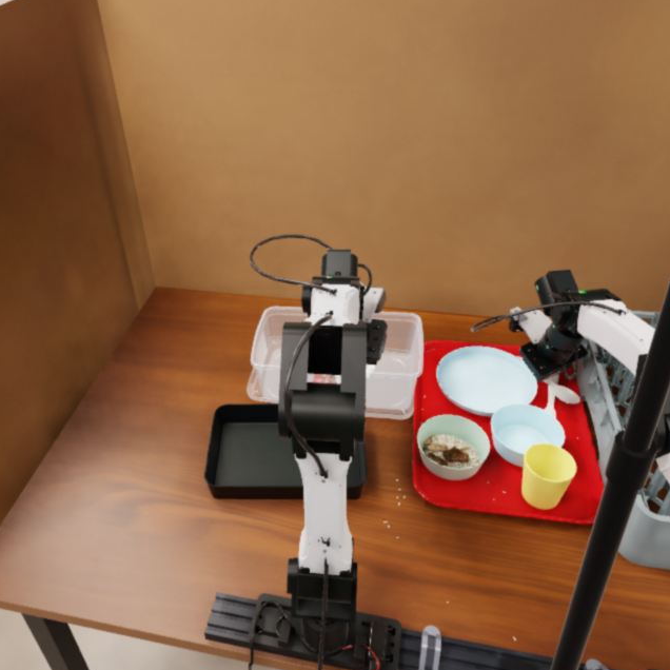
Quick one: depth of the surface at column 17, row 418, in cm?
106.5
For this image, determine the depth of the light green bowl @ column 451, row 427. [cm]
119.7
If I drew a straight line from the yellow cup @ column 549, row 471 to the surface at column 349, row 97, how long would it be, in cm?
74.8
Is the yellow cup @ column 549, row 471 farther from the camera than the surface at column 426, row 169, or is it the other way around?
surface at column 426, row 169
